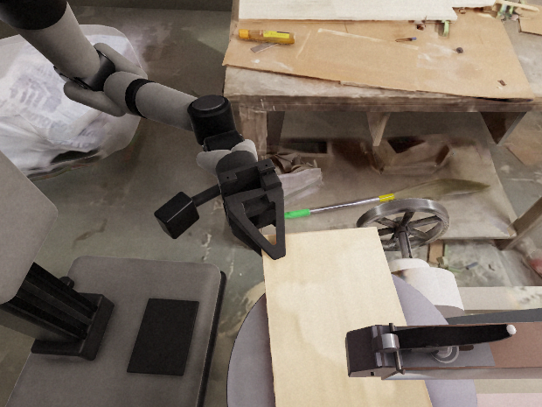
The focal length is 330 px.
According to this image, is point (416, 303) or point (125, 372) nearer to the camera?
point (416, 303)

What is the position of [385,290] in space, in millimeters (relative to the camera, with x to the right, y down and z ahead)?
(118, 89, 337)

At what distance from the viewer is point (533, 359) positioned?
0.608ft

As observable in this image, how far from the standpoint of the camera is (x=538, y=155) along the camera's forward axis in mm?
1585

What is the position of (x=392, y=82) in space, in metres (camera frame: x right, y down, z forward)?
(0.271, -0.269, 0.730)

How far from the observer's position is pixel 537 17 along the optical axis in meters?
0.896

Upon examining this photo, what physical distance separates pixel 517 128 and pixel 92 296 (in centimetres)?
205.7

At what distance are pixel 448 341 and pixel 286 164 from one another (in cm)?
108.6

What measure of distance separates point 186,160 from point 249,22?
842mm

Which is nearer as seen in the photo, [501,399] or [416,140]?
[501,399]

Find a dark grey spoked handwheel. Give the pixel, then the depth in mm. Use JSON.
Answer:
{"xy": [398, 207], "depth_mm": 470}

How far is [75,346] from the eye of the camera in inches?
34.35

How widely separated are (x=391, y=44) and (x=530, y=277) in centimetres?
106.9

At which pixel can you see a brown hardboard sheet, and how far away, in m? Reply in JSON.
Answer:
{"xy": [475, 30], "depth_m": 0.857}

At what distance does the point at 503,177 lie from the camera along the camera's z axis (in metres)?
1.510

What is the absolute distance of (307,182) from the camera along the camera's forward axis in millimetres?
1161

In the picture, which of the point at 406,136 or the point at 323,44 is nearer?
the point at 323,44

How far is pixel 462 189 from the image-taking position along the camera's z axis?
1.315 metres

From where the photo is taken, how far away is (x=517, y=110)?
2.444ft
